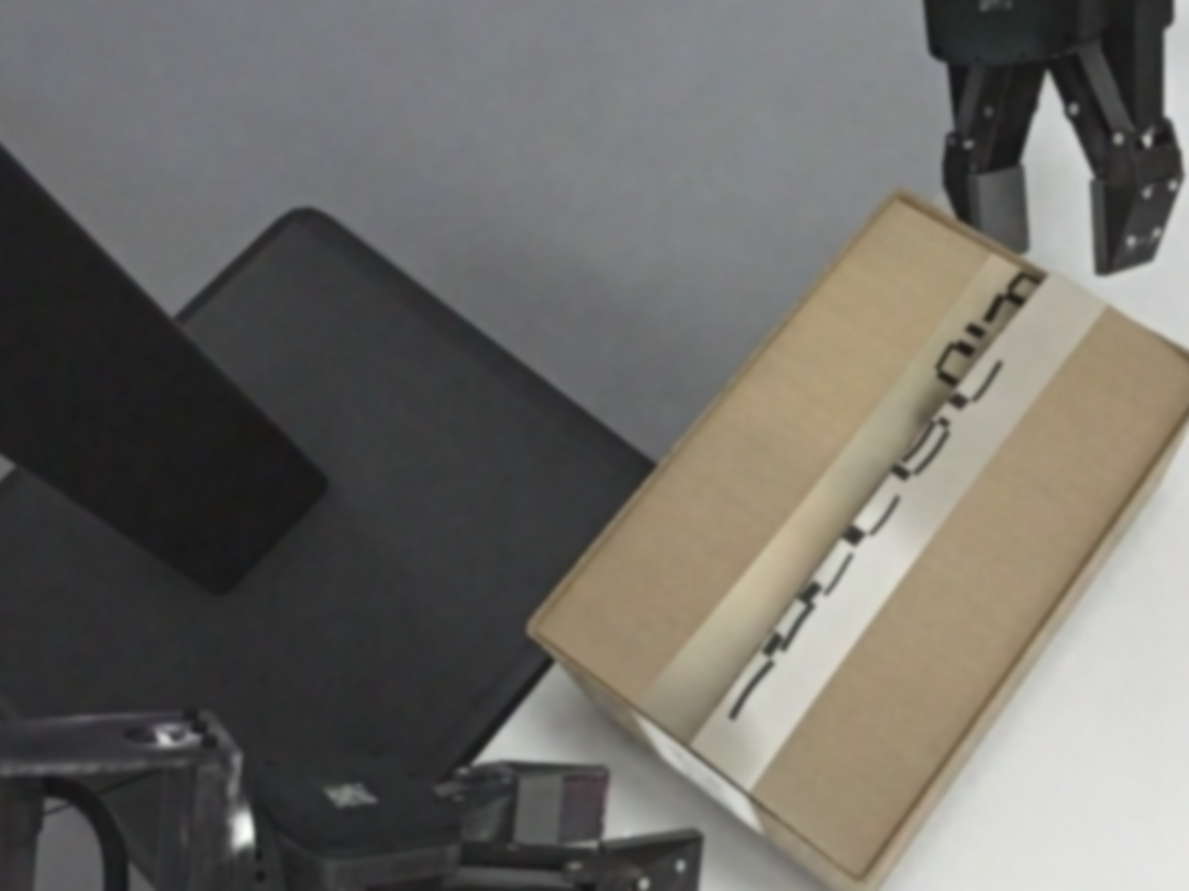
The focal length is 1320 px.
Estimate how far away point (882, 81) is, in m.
1.644
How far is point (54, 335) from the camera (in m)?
0.878
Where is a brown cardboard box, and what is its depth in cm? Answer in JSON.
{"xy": [760, 560], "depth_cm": 45.5}
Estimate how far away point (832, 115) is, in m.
1.632
